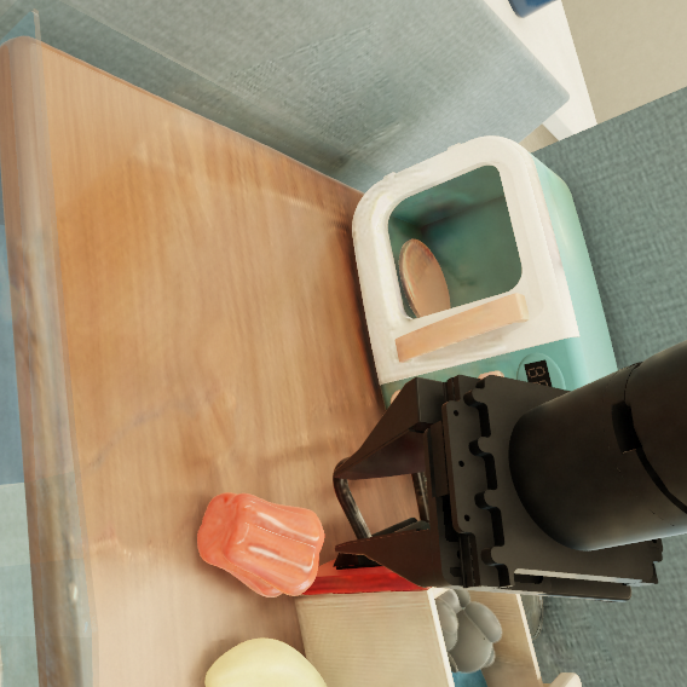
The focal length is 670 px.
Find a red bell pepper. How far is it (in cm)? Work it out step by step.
Pixel: (241, 526)
Edges: (198, 530), (317, 561)
Size in pixels = √((317 − 198)² + (561 − 530)²) = 123 px
True size ≈ 6.2 cm
Depth = focal length × true size / size in pixels = 670 × 6.2 / 123 = 33.8 cm
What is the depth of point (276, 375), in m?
0.430
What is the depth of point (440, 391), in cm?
28.6
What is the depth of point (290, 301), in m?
0.464
